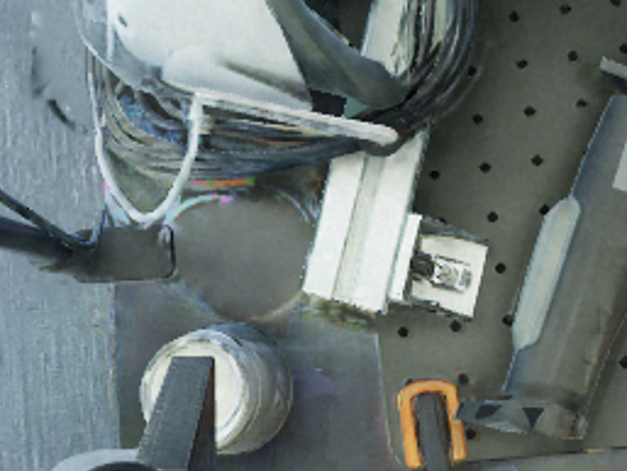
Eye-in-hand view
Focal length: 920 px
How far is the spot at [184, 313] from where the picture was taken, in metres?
0.483
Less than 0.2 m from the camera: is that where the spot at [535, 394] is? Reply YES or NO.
NO
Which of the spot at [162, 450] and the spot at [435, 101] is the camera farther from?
spot at [435, 101]
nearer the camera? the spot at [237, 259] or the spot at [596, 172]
spot at [596, 172]
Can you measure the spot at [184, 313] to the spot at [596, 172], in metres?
0.218
